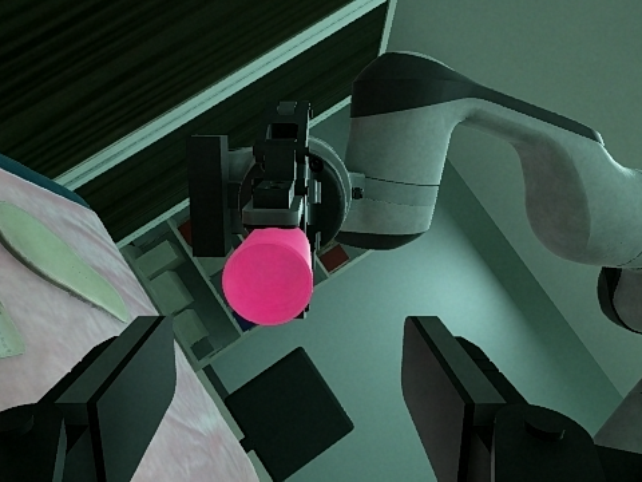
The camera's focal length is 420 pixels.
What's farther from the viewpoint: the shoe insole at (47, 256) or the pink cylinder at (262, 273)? the shoe insole
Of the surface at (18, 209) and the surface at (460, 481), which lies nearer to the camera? the surface at (460, 481)
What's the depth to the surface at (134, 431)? about 7.9 centimeters
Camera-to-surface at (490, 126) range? about 40.5 centimeters
